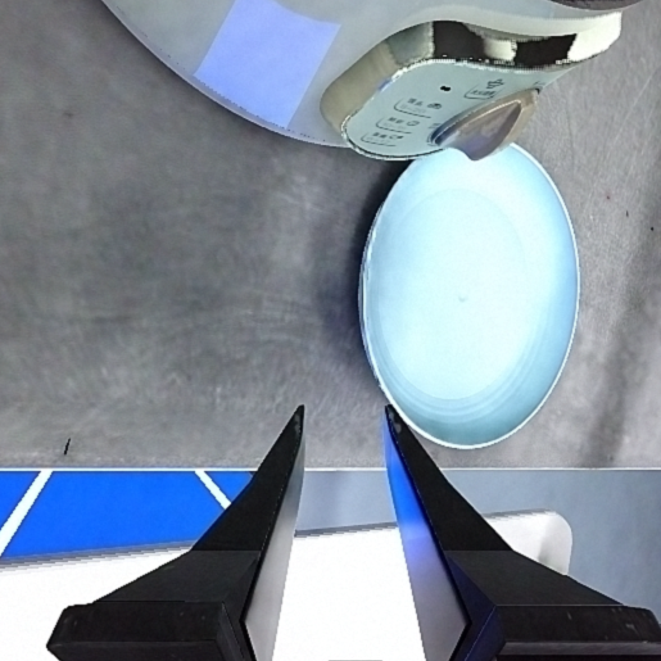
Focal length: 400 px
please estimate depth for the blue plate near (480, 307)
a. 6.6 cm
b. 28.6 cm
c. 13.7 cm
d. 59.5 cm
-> b. 28.6 cm
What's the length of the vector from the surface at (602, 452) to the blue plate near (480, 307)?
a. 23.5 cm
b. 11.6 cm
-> a. 23.5 cm
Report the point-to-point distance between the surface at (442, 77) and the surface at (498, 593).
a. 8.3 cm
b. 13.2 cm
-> b. 13.2 cm
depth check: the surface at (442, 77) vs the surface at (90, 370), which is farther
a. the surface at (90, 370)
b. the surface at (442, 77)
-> a. the surface at (90, 370)
